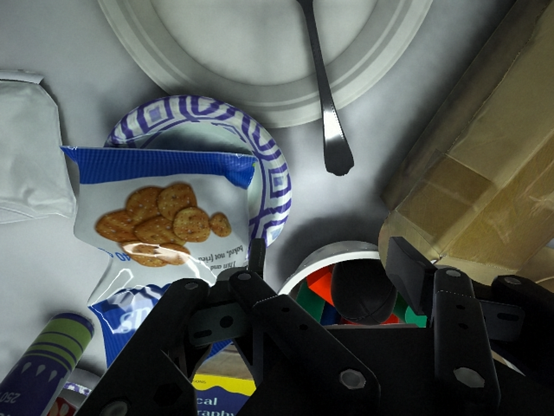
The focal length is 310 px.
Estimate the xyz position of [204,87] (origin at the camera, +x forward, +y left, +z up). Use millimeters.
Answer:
(231, 53, 89)

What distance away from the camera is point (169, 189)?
23.2 cm

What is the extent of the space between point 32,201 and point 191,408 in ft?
0.910

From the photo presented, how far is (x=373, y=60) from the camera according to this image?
0.220 metres

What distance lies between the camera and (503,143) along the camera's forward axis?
186 millimetres

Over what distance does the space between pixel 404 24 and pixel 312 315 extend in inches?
9.53

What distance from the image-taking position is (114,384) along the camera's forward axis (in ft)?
0.229

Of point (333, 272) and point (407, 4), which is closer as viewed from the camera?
point (407, 4)

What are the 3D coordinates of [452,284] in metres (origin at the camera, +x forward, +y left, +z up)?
(0.110, -0.061, -0.027)

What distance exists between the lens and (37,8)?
0.219m

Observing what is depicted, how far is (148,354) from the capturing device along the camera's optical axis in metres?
0.078

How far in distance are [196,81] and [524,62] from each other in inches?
8.06

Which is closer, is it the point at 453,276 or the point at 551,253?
the point at 453,276

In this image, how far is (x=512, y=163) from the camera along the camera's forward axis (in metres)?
0.184

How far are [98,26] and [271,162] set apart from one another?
0.514ft

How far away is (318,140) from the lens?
26.7 cm

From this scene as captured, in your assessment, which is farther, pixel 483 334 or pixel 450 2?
pixel 450 2

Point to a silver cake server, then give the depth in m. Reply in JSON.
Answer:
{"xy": [338, 166], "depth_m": 0.240}
